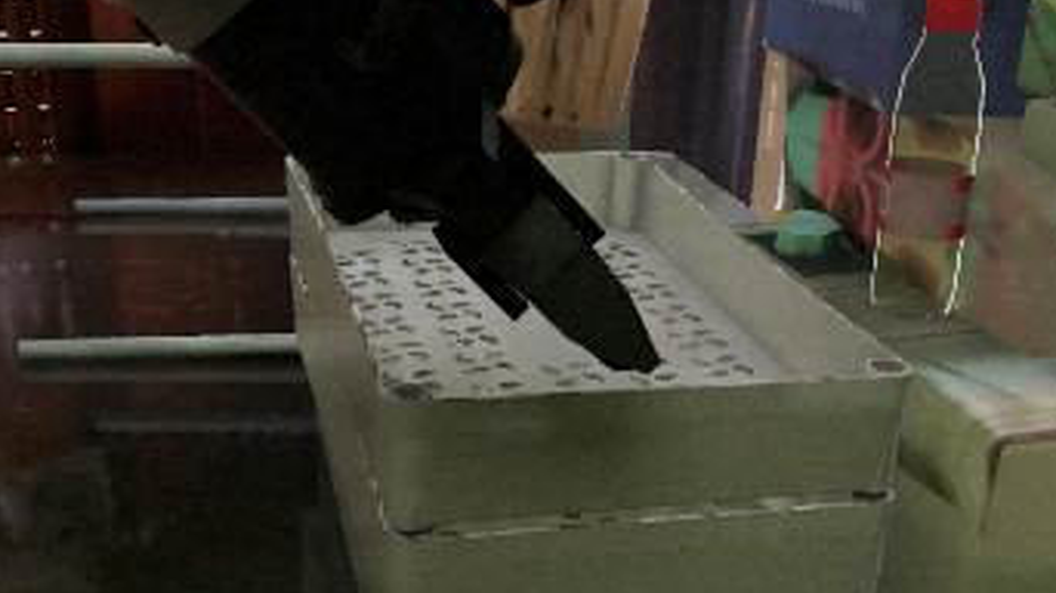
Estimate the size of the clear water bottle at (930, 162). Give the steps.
Actual span ~ 13.0 cm
Endpoints: (910, 317), (948, 31)
Span in the image = sqrt((948 - 910)**2 + (317 - 31)**2) = 289 px
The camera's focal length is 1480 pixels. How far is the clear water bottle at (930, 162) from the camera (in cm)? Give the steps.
Depth = focal length * actual span / span in the image = 1480 * 13.0 / 289 = 66.6 cm
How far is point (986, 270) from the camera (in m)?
0.694
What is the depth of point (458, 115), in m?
0.426
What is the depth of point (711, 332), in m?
0.716
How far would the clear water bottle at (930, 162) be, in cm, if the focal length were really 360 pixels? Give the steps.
Depth = focal length * actual span / span in the image = 360 * 13.0 / 289 = 16.2 cm
